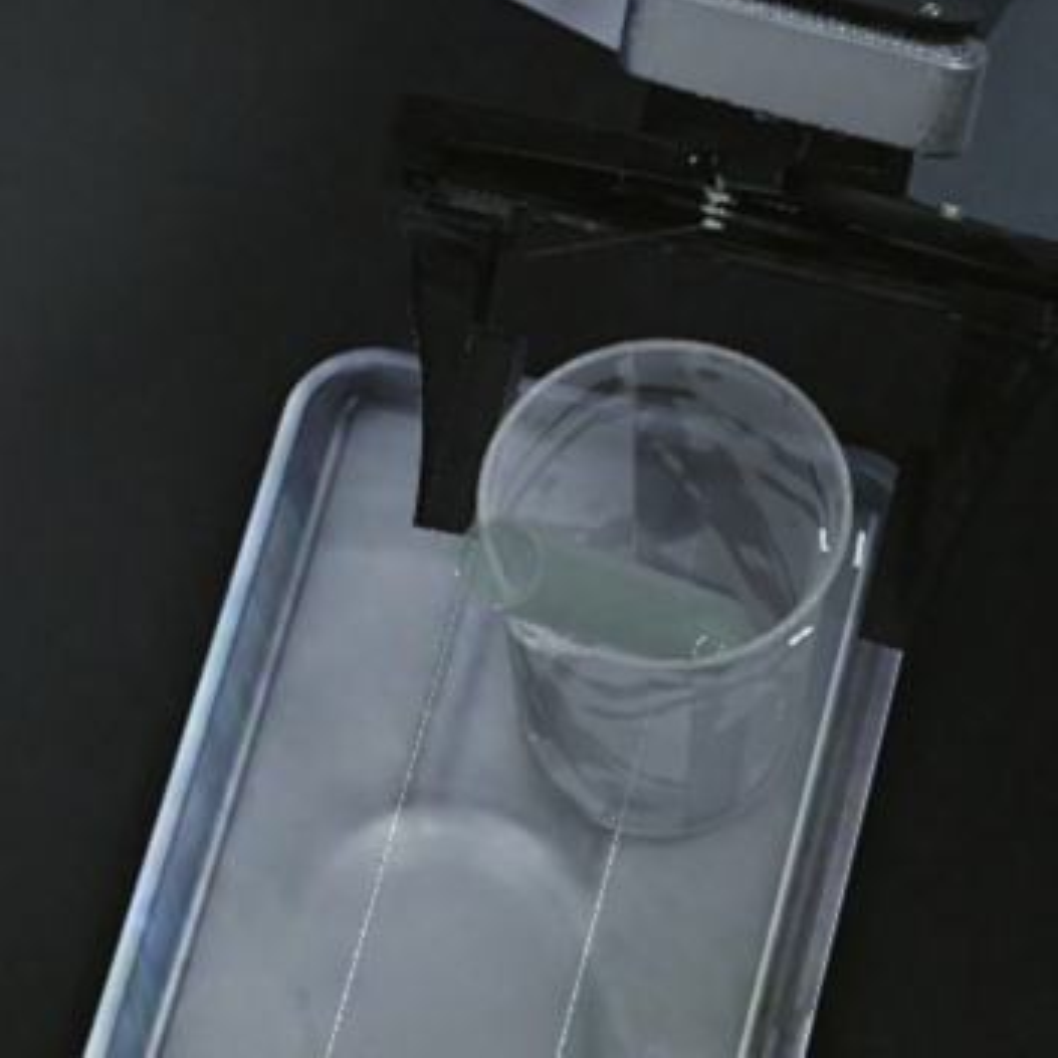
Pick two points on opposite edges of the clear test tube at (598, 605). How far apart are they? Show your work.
Actual span ≈ 1.8 cm
Edges: (587, 638), (617, 555)
Span in the image = √((617 − 587)² + (638 − 555)²) = 88 px
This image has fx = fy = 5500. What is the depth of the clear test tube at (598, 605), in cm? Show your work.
Depth = focal length × actual span ÷ span in the image = 5500 × 1.8 ÷ 88 = 112.5 cm
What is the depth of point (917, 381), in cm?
127.9
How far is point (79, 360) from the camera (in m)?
1.292
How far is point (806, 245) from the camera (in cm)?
119.2
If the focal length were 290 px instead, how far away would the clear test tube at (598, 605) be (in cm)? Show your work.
Depth = focal length × actual span ÷ span in the image = 290 × 1.8 ÷ 88 = 5.9 cm
